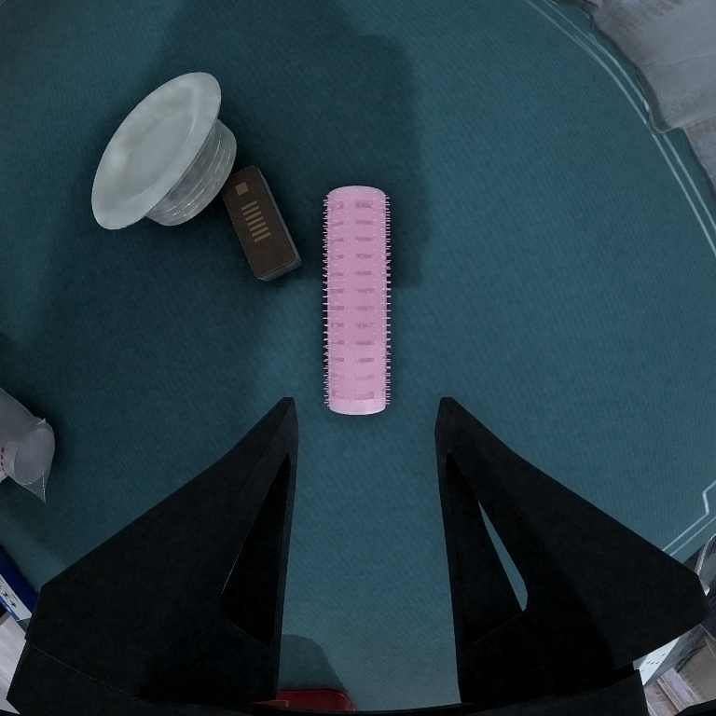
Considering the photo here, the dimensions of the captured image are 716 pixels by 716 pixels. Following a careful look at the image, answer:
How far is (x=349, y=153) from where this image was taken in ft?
0.411

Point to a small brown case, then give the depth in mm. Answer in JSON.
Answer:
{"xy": [265, 220], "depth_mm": 115}

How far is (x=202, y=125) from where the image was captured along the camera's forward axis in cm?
8.3

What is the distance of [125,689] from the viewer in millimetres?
18

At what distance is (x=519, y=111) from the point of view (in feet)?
0.386

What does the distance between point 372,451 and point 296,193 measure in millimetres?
107

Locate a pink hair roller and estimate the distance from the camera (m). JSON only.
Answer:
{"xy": [354, 203], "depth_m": 0.109}

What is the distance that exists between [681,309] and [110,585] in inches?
8.78

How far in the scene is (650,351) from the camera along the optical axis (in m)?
0.132

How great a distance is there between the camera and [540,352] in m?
0.136

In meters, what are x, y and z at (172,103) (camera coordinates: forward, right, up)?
(0.097, -0.069, 0.094)

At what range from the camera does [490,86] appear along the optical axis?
0.380 feet

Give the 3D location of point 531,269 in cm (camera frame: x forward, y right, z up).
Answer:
(13.1, 7.1, 3.6)

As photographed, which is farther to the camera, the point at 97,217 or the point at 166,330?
the point at 166,330

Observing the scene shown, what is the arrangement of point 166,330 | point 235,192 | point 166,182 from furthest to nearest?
point 166,330 > point 235,192 > point 166,182

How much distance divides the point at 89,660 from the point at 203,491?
32 mm

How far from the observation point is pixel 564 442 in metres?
0.141

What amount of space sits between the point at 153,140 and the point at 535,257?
15.7 cm

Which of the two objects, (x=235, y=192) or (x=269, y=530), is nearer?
(x=269, y=530)
